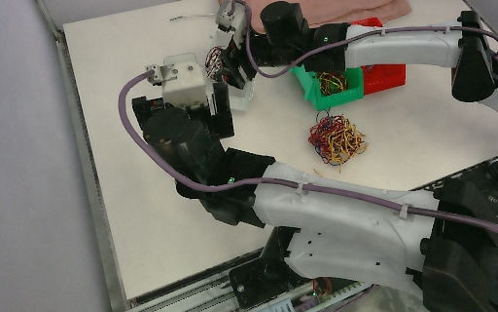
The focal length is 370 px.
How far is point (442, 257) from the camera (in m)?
0.296
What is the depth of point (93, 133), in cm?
79.4
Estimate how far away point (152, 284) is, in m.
0.659
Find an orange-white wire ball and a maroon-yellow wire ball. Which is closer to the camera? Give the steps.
Orange-white wire ball: at (208, 68), depth ≈ 79.0 cm
Maroon-yellow wire ball: at (326, 87), depth ≈ 89.2 cm
Depths: 79.0 < 89.2
Closer: orange-white wire ball
